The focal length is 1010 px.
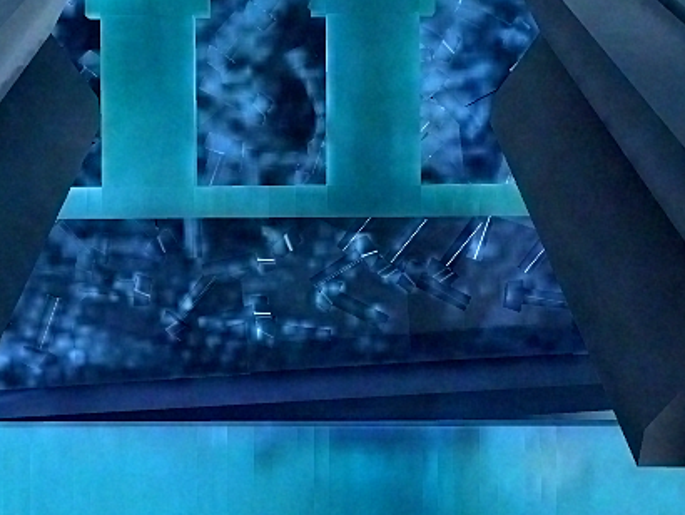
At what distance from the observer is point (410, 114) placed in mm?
126

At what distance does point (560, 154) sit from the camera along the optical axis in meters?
0.091

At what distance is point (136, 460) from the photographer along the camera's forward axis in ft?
0.420

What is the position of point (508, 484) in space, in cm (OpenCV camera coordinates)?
(2.0, 2.8, 13.0)

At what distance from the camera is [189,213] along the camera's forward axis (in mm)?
126

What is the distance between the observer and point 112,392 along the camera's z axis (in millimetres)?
142

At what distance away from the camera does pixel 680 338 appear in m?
0.065

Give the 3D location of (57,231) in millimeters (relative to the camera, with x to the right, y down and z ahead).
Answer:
(-42, -4, 145)

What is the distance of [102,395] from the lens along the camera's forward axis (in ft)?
0.460

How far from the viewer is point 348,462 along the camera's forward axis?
0.424 ft

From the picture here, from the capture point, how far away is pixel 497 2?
0.475 ft
